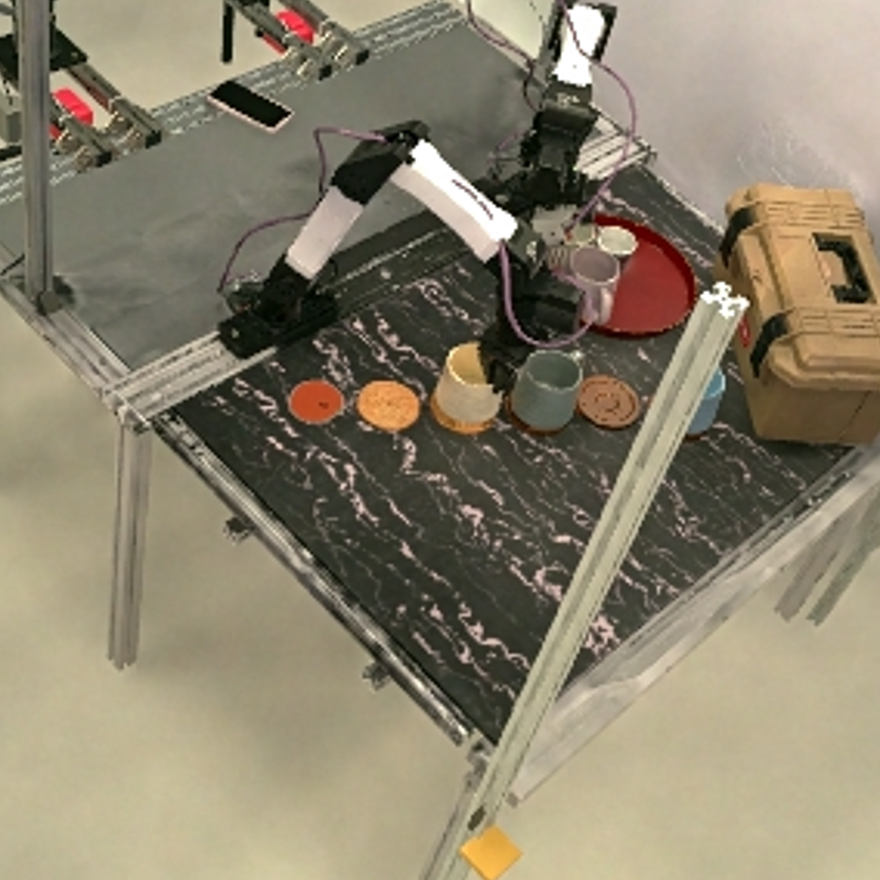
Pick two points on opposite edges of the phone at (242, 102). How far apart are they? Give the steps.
Actual size ≈ 15.3 cm
Edge pixels: (213, 88), (284, 123)
Apparent size = sqrt((284 - 213)^2 + (123 - 88)^2) = 79 px
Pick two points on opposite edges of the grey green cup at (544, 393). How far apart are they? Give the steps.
Actual size ≈ 12.8 cm
Edge pixels: (538, 427), (553, 350)
Apparent size = sqrt((553 - 538)^2 + (427 - 350)^2) = 78 px
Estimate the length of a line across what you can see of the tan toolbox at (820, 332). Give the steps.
Actual size ≈ 46.3 cm
Edge pixels: (781, 185), (850, 445)
Apparent size = sqrt((850 - 781)^2 + (445 - 185)^2) = 269 px
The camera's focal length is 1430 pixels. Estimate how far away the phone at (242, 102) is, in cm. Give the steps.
Depth = focal length * actual size / apparent size = 1430 * 15.3 / 79 = 276.9 cm
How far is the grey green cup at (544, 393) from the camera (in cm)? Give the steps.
Depth = focal length * actual size / apparent size = 1430 * 12.8 / 78 = 234.7 cm
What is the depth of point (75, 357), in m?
2.181
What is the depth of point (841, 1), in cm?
241.9
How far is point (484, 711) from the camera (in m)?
1.921
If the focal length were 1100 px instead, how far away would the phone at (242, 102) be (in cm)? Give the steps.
Depth = focal length * actual size / apparent size = 1100 * 15.3 / 79 = 213.0 cm
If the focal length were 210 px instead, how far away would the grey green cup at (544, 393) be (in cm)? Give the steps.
Depth = focal length * actual size / apparent size = 210 * 12.8 / 78 = 34.5 cm
